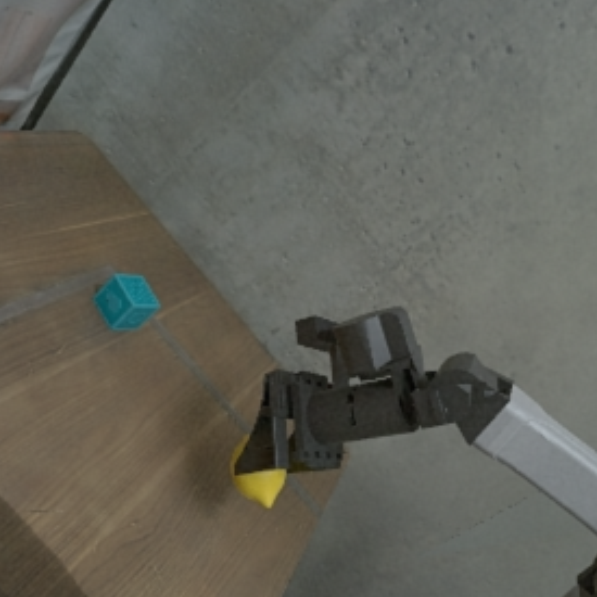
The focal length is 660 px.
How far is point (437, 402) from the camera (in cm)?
58.7
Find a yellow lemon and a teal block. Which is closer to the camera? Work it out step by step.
Yellow lemon: pixel (255, 489), depth ~ 71.2 cm
Teal block: pixel (133, 300), depth ~ 86.5 cm
Depths: 71.2 < 86.5
Closer: yellow lemon
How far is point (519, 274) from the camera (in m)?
1.022
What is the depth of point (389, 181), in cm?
103.0
